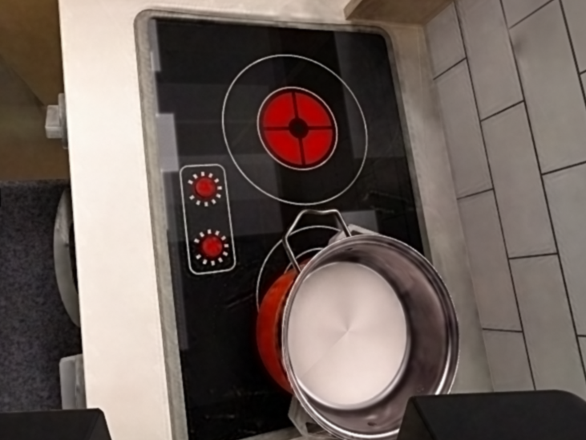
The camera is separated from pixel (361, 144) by 32.1cm.
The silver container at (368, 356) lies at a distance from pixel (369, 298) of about 3.1cm.
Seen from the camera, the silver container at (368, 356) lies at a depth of 25.0cm.
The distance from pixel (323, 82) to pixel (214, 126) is 8.7cm.
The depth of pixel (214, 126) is 28.1cm.
